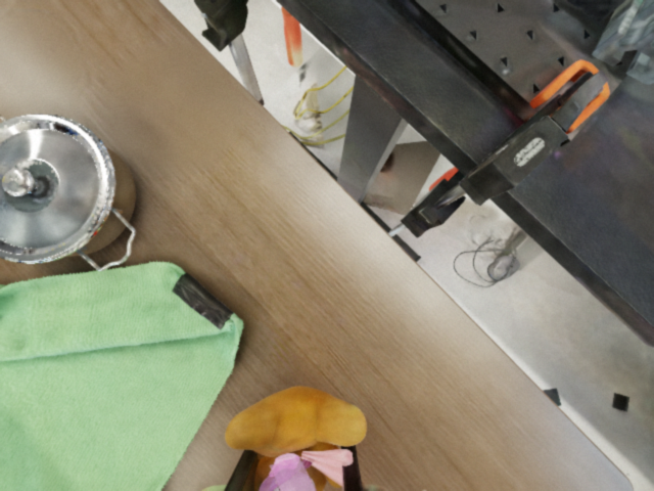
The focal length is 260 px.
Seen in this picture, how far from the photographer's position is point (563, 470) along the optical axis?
7.40 inches

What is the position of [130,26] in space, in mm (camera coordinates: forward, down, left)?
(211, -179, 160)

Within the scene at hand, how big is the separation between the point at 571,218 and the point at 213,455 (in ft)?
0.956

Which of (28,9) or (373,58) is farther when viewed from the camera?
(28,9)

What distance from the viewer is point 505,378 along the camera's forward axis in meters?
0.193

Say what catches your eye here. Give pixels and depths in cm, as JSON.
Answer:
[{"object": "silver pot", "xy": [117, 220], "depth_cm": 18.3}]

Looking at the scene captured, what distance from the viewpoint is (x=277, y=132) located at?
20.5cm

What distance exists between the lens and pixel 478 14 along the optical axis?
0.535ft

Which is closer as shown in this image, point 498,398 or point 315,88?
point 498,398

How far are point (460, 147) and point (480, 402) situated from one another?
0.183 meters

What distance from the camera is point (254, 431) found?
0.354 ft

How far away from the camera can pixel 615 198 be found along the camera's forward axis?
0.166 m

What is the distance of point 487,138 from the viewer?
168 millimetres

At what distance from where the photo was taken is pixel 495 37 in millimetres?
162

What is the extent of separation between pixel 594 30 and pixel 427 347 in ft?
0.765

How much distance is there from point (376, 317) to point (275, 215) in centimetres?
11.0

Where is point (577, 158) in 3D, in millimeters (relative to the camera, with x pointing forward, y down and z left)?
(168, -57, -163)

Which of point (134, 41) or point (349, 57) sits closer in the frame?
point (349, 57)
